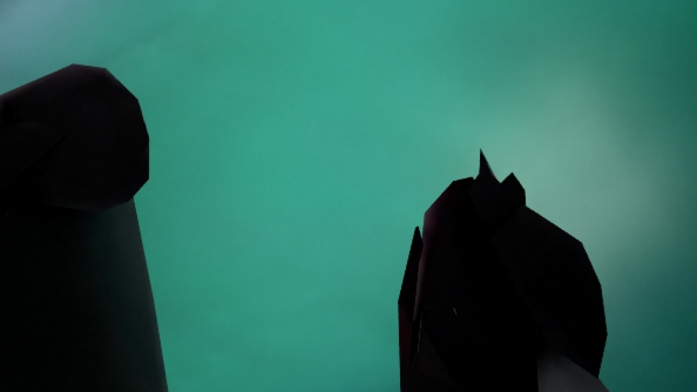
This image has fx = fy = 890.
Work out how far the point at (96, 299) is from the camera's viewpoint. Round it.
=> Around 7 cm.
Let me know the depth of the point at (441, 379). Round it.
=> 8 cm from the camera.
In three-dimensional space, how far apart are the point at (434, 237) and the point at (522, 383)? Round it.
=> It comes to 2 cm.
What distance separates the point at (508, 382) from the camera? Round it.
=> The depth is 7 cm.
